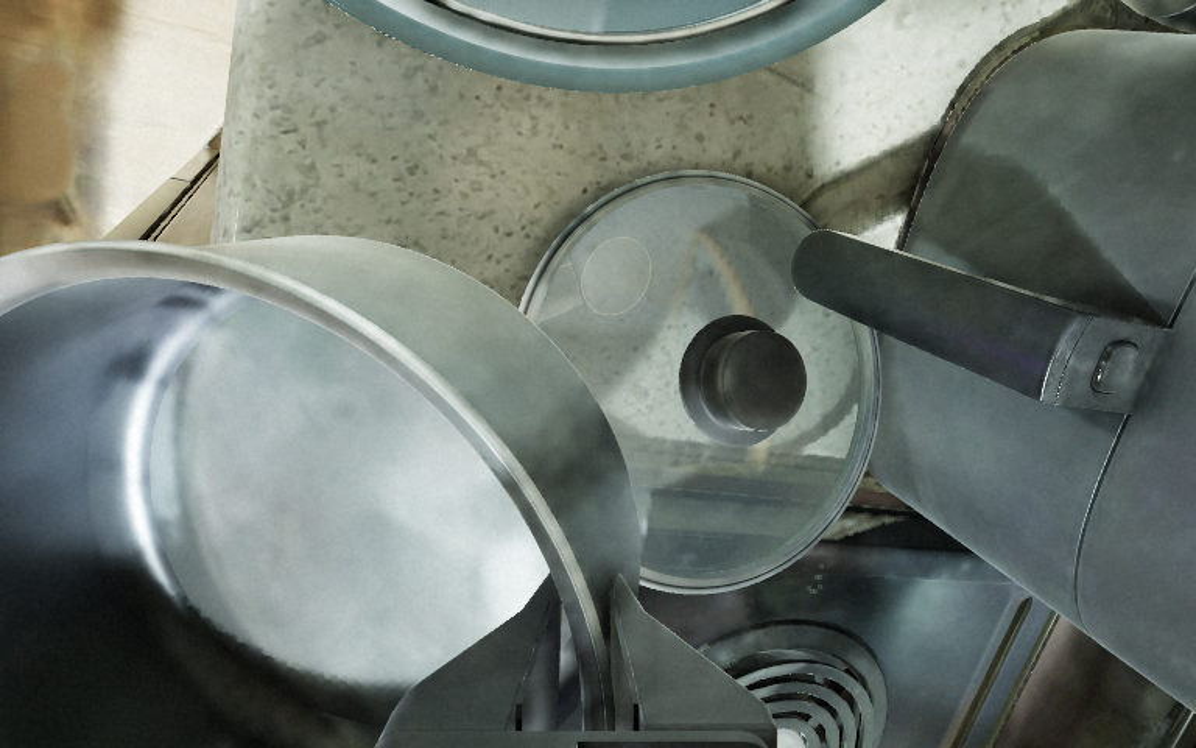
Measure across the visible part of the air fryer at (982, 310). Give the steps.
Physical span ~ 23.4 cm
Opposite edges: (923, 515), (1062, 33)
Span in the image = sqrt((1062 - 923)**2 + (515 - 33)**2) = 502 px
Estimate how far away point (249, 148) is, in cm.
32.2
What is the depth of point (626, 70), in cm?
23.1
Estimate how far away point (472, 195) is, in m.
0.353
